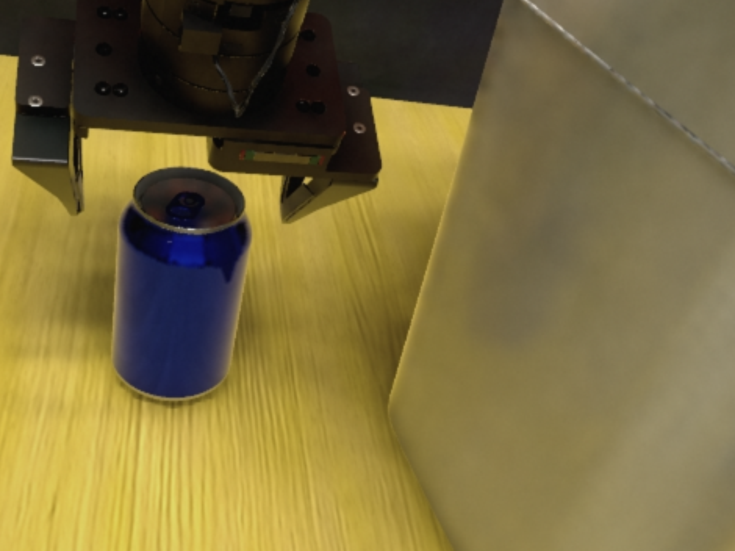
Query: What depth would a depth sensor at the camera report for the point at x=576, y=514? Answer in a sentence.
Result: I'd estimate 33.2 cm.
Query: Need to know the nearer one: the point at x=646, y=442 or the point at x=433, y=432. Answer in a sentence.
Result: The point at x=646, y=442 is nearer.
Query: Tell me the distance between the camera and the point at x=734, y=345. Answer in a sentence.
Result: Its depth is about 26.1 cm.
Query: How far is it from the point at x=576, y=514 over to the point at x=646, y=442? Tell me briefly.
Result: 5.2 cm
Query: Depth-wise, the point at x=265, y=182 or the point at x=437, y=387: which comes first? Tell me briefly.
Result: The point at x=437, y=387, I think.
Query: How far do you reckon the point at x=437, y=387 is from the point at x=265, y=182? Tell me briefly.
Result: Estimated: 27.6 cm.
Query: Along the viewing direction, how far away is the point at x=286, y=191? Tell me briefly.
Result: Somewhere near 41.7 cm.
Query: Measure the point at x=734, y=345 to the point at x=286, y=191, straight line. Answer in a sentence.
Result: I'd say 22.4 cm.
